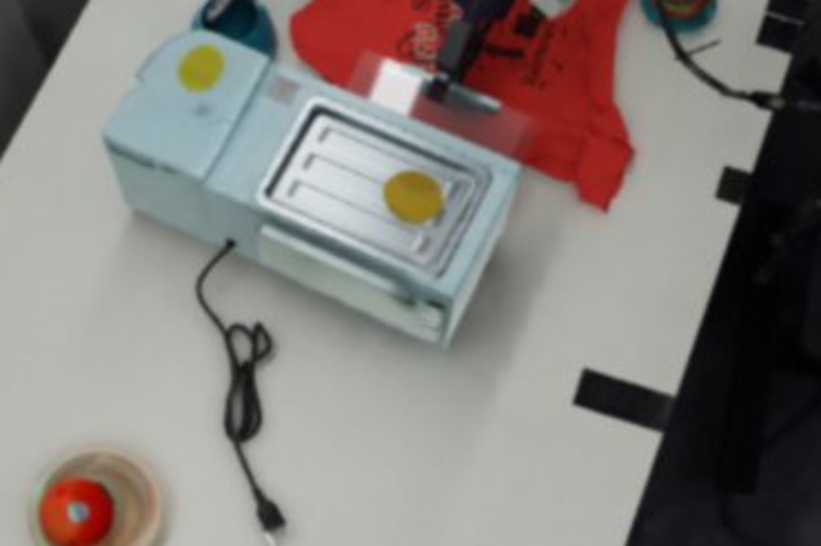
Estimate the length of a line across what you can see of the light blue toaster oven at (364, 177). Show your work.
Actual span: about 46.1 cm
Edges: (136, 71), (498, 239)
Apparent span = sqrt((498 - 136)^2 + (239 - 71)^2) = 399 px
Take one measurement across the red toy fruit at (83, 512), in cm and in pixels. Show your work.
Actual span: about 8.3 cm
Edges: (39, 512), (113, 512)
Apparent span = 113 - 39 = 74 px
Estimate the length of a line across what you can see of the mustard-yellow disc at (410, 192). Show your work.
Actual span: about 6.8 cm
Edges: (393, 175), (434, 217)
Apparent span = sqrt((434 - 393)^2 + (217 - 175)^2) = 59 px
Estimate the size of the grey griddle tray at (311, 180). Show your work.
Actual span: about 23.0 cm
Edges: (281, 144), (467, 228)
Apparent span = sqrt((467 - 281)^2 + (228 - 144)^2) = 204 px
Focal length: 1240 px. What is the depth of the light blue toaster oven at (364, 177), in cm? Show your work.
Depth = focal length * actual span / apparent span = 1240 * 46.1 / 399 = 143.3 cm
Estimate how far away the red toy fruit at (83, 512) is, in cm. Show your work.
Depth = focal length * actual span / apparent span = 1240 * 8.3 / 74 = 139.1 cm
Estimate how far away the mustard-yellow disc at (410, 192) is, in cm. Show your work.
Depth = focal length * actual span / apparent span = 1240 * 6.8 / 59 = 142.9 cm
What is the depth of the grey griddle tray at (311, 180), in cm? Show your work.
Depth = focal length * actual span / apparent span = 1240 * 23.0 / 204 = 139.8 cm
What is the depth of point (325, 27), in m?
1.692
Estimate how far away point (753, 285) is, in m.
2.271
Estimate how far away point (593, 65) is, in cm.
163.8
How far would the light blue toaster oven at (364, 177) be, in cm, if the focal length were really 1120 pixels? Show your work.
Depth = focal length * actual span / apparent span = 1120 * 46.1 / 399 = 129.4 cm
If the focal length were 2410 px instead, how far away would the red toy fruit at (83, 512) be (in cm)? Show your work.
Depth = focal length * actual span / apparent span = 2410 * 8.3 / 74 = 270.3 cm
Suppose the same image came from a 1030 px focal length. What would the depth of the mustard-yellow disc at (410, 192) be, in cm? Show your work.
Depth = focal length * actual span / apparent span = 1030 * 6.8 / 59 = 118.7 cm
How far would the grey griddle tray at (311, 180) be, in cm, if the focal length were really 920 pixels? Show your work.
Depth = focal length * actual span / apparent span = 920 * 23.0 / 204 = 103.7 cm
